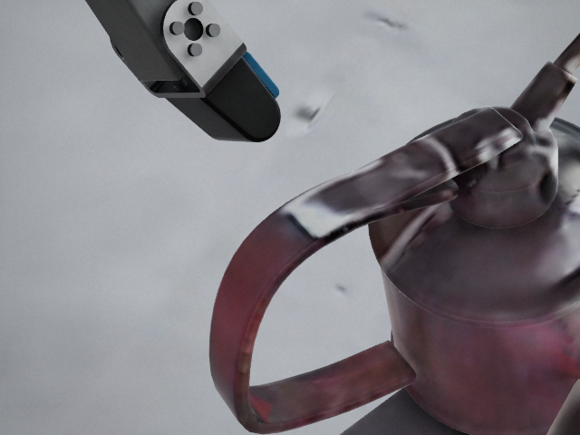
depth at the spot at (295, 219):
37 centimeters
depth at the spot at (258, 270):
37 centimeters
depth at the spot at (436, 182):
38 centimeters
